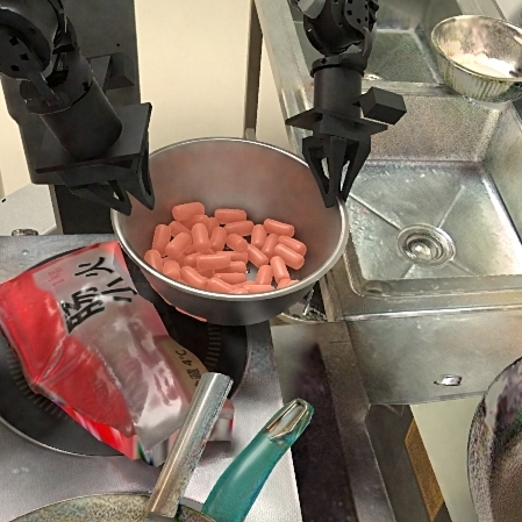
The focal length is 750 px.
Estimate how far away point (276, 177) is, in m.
0.93
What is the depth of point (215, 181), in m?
0.94
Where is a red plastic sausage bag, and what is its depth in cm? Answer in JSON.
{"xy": [74, 317], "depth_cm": 78.0}
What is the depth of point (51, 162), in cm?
67.7
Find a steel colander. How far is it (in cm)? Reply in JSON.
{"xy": [485, 66], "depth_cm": 162.6}
